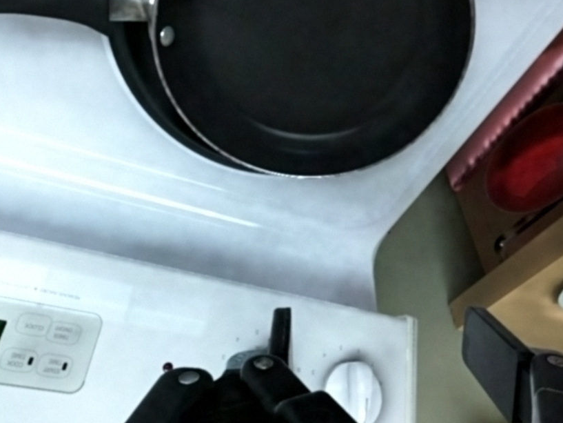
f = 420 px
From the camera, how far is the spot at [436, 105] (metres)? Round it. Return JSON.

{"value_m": 0.30}

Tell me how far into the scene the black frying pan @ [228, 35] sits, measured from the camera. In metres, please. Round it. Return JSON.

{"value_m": 0.30}

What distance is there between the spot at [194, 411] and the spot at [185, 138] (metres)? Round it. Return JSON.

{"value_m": 0.31}

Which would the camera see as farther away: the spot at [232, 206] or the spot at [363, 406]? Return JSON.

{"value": "spot at [232, 206]"}

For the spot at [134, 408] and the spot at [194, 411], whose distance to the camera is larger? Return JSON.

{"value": "spot at [134, 408]"}

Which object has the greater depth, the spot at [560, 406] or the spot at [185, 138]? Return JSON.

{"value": "spot at [185, 138]"}

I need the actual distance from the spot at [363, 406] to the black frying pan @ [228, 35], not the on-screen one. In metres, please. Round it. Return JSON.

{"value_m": 0.28}

